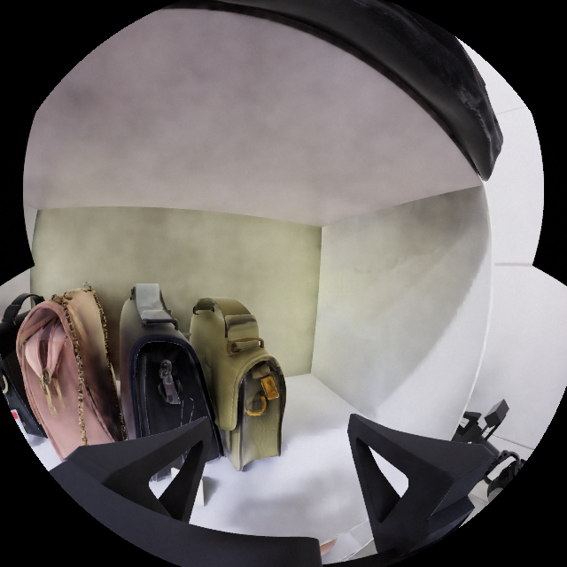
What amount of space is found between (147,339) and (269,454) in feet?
0.59

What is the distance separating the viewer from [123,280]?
277 mm

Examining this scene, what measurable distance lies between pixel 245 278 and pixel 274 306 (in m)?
0.07

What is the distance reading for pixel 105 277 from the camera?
0.860 feet

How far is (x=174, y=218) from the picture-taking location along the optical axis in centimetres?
30.6

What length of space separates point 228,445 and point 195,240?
0.991 ft

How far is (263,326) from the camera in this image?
380 millimetres

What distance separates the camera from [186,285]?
1.056ft

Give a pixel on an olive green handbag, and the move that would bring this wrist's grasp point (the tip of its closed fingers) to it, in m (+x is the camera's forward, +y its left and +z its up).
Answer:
[227,367], offset (0.058, 0.042, 0.012)

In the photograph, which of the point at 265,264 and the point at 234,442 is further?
the point at 265,264

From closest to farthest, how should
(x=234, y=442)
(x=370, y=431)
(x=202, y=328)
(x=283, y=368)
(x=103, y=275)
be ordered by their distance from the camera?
(x=370, y=431)
(x=234, y=442)
(x=202, y=328)
(x=103, y=275)
(x=283, y=368)

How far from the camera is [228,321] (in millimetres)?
160

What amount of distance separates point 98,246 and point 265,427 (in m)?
0.37

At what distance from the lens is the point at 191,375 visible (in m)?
0.15

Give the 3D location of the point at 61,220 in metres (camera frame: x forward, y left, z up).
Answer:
(0.210, 0.409, 0.117)

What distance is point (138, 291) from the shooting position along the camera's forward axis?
6.69 inches

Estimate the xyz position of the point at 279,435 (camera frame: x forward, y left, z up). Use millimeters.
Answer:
(170, 4, -153)

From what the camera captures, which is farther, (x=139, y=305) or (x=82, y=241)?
(x=82, y=241)
